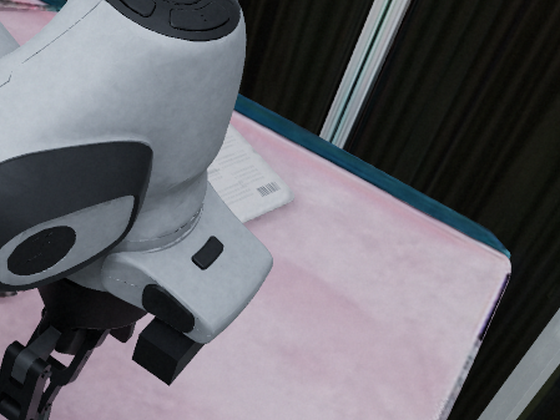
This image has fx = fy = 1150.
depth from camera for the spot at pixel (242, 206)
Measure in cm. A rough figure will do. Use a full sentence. Relative to the camera, the spot at pixel (242, 206) sits at a depth of 130 centimeters.
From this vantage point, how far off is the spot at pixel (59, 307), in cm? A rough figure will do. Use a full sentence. In this image, the depth of the spot at pixel (59, 307) is roughly 63 centimeters.
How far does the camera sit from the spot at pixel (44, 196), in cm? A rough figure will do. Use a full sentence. The distance from the camera to the spot at pixel (44, 196) comes out to 46 centimeters.
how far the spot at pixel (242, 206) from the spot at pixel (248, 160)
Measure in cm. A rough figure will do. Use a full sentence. The vector from the spot at pixel (242, 206) to the spot at pixel (248, 160) has a length of 7 centimeters.
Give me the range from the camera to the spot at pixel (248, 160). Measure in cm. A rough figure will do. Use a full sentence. In this image, the depth of the spot at pixel (248, 160) is roughly 134 centimeters.
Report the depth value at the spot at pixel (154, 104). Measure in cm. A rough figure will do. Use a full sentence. The spot at pixel (154, 104) sits 49 centimeters from the camera.
